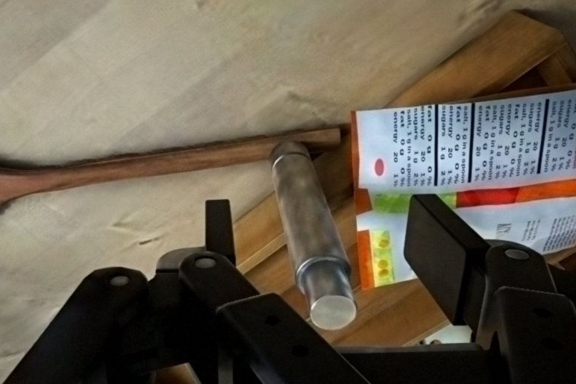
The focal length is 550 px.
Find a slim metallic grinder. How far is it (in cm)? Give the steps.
Location: (315, 255)
Edge pixels: (286, 243), (335, 226)
Size in pixels = √((335 − 286)² + (243 − 226)²) = 52 px
True size ≈ 2.4 cm
Depth = focal length × true size / size in pixels = 550 × 2.4 / 52 = 25.4 cm
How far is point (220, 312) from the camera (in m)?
0.100
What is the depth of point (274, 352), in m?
0.086
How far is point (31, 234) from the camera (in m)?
0.391
